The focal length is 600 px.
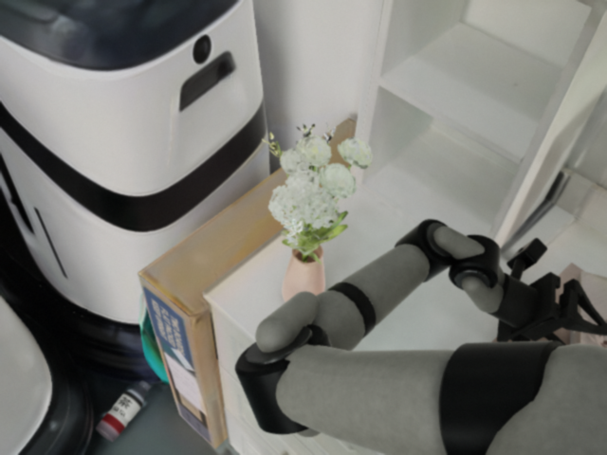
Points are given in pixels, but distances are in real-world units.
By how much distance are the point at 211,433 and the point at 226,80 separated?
847 millimetres

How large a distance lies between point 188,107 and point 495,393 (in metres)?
0.977

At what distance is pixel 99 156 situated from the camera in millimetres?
1110

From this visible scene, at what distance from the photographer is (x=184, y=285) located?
1.063m

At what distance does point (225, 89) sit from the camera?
1262mm

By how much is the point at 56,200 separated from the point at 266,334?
33.59 inches

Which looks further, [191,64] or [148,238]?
[148,238]

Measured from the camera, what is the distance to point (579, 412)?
0.306m

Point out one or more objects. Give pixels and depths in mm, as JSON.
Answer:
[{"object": "small drink bottle", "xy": [128, 411], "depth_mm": 1562}]

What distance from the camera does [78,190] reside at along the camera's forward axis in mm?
1174

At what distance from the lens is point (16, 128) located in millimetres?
1124

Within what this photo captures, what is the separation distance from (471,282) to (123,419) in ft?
3.809

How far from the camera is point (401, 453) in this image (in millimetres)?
394

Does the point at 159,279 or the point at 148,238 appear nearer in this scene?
the point at 159,279

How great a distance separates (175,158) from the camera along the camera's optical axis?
1.200 meters

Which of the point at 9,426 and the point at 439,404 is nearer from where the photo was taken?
the point at 439,404

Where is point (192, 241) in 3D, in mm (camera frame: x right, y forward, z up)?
(-211, 1132, -26)

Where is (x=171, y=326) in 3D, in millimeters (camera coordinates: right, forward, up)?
(-251, 1134, -188)
